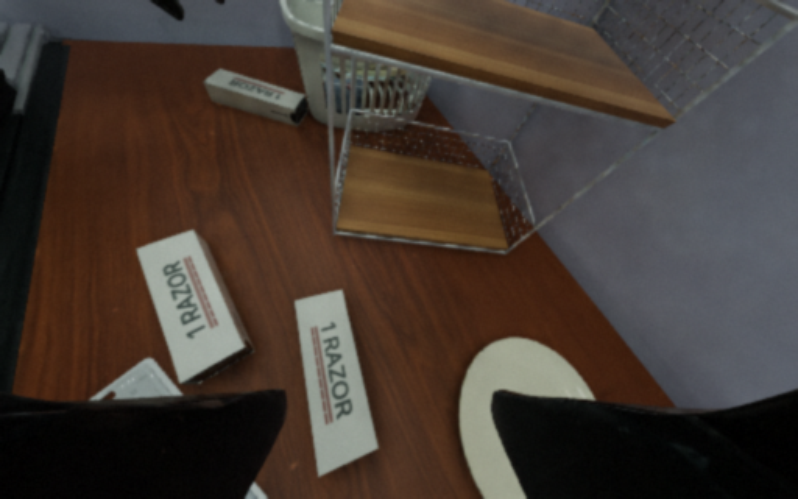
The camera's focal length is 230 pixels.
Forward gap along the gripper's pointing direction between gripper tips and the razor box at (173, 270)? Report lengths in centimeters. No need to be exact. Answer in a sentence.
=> The along-axis distance from the fingertips to the razor box at (173, 270) works out to 17 centimeters.
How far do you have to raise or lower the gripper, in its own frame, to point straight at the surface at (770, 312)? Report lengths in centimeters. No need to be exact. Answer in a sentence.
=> The up/down move of the end effector in its own frame that lines it up with the surface at (770, 312) is 5 centimeters down.
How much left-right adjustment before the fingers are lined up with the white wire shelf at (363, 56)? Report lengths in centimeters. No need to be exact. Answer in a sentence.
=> The off-center distance of the white wire shelf at (363, 56) from the gripper centerline is 2 centimeters to the left.
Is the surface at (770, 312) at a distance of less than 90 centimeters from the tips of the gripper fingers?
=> Yes.
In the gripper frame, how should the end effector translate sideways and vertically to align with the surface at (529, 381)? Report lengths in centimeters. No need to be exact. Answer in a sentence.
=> To center the surface at (529, 381) on the tool axis, the gripper moves 18 centimeters to the right and 17 centimeters down.
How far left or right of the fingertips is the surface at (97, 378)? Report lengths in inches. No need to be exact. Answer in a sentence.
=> To line the gripper up with the surface at (97, 378), it needs to move 12 inches to the left.
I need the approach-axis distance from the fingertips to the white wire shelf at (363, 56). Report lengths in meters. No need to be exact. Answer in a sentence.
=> The forward distance from the fingertips along the approach axis to the white wire shelf at (363, 56) is 0.12 meters.
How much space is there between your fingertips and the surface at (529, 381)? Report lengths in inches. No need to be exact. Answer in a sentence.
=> The surface at (529, 381) sits 12 inches from the gripper's fingertips.
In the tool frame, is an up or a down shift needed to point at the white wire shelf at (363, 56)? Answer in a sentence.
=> In the gripper's own frame, the vertical direction toward the white wire shelf at (363, 56) is up.
